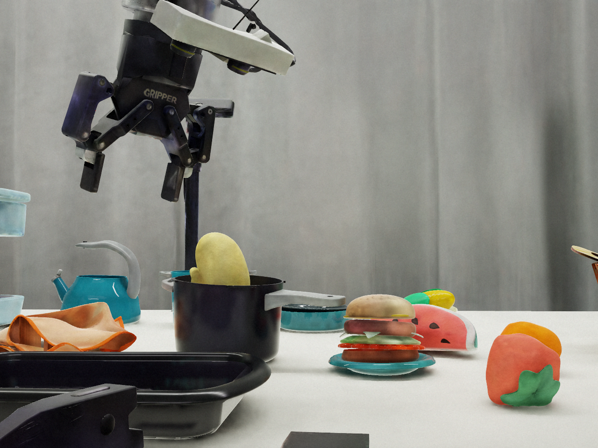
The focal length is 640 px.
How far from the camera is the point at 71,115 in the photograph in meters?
0.556

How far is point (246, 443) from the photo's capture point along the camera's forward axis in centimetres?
37.7

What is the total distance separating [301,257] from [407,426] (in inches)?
35.55

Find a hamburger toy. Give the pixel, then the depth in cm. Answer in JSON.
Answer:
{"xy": [380, 339], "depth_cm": 57.2}

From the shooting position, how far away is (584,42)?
1.277m

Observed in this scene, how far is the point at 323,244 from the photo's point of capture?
1301 mm

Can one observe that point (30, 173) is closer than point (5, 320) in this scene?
No

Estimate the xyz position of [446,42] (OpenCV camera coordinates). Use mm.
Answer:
(299, -368, 1294)

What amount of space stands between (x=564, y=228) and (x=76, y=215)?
106.2cm

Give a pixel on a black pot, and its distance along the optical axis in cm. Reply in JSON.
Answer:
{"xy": [255, 315], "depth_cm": 62.0}

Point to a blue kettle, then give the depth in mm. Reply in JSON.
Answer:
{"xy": [87, 291], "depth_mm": 970}

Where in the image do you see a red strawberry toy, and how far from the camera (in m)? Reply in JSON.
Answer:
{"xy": [526, 366], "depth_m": 0.449}

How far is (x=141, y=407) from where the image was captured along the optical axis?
1.246ft

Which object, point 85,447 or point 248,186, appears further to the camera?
point 248,186

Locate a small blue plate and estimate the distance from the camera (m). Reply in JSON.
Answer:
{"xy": [430, 361], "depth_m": 0.579}

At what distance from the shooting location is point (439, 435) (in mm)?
391

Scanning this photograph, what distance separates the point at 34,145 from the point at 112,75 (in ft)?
0.849

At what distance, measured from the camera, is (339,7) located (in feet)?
4.328

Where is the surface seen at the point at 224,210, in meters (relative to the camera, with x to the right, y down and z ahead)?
(-0.157, -0.029, 1.341)

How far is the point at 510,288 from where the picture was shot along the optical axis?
126.7cm

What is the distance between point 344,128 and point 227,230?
12.66 inches

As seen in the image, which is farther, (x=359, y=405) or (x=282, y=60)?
(x=282, y=60)
